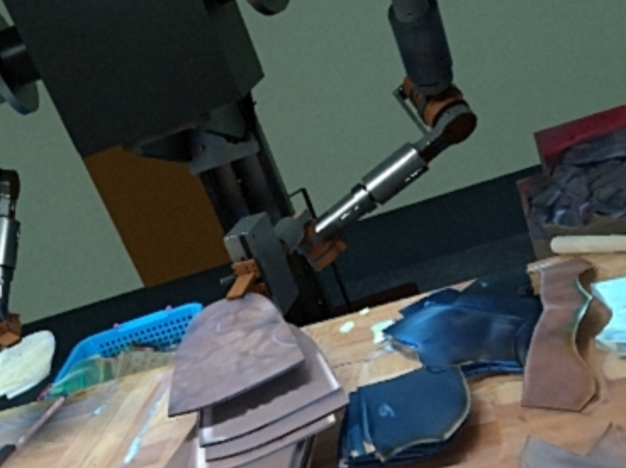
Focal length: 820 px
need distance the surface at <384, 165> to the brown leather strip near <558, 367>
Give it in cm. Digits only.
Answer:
59.1
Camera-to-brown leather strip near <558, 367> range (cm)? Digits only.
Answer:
85.8
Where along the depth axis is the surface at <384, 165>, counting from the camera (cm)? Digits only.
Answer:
137.4
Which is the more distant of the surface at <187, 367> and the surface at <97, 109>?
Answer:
surface at <97, 109>
